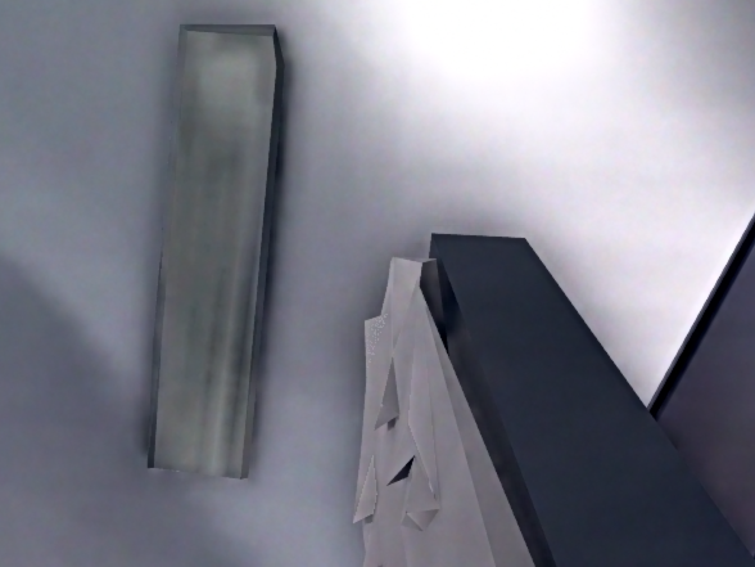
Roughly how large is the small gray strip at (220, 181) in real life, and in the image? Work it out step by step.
Physical size ≈ 2.5 cm
Edge pixels: (196, 472), (233, 24)
Size in pixels = √((233 − 196)² + (472 − 24)²) = 450 px
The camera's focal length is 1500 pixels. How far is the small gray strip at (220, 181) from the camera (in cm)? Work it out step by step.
Distance from the camera = focal length × physical size / size in pixels = 1500 × 2.5 / 450 = 8.3 cm
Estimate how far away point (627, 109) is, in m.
0.078
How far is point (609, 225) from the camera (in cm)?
8.0
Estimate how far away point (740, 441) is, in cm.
8.5
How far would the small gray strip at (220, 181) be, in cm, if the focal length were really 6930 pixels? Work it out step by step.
Distance from the camera = focal length × physical size / size in pixels = 6930 × 2.5 / 450 = 38.5 cm
